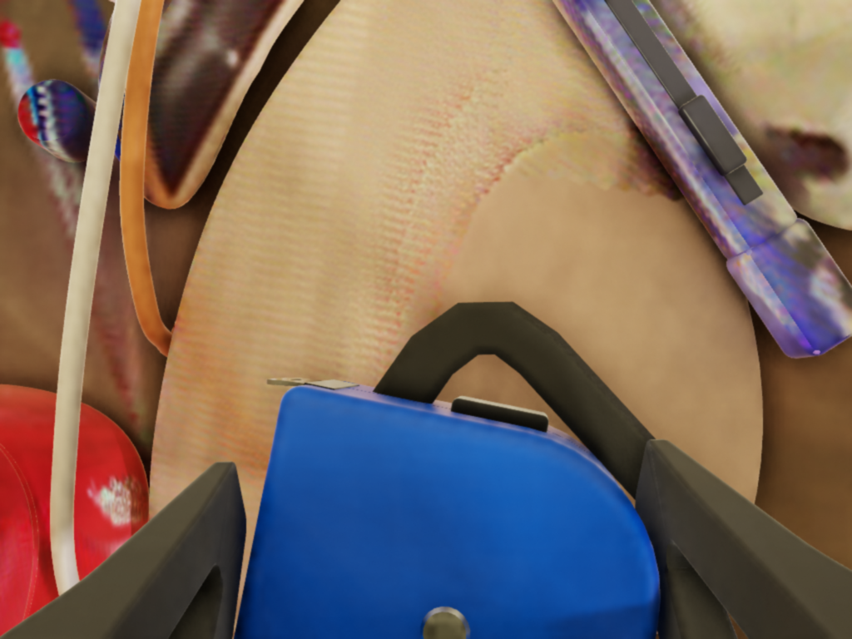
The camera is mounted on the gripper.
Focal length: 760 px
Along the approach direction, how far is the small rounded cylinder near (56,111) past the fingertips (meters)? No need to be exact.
0.10 m
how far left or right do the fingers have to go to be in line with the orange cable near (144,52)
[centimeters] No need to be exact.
left 6 cm
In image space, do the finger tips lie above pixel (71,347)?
no
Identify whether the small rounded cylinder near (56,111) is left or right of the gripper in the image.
left
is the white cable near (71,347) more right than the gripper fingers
no
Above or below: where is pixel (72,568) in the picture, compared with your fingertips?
below
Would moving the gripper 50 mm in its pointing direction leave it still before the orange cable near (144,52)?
yes
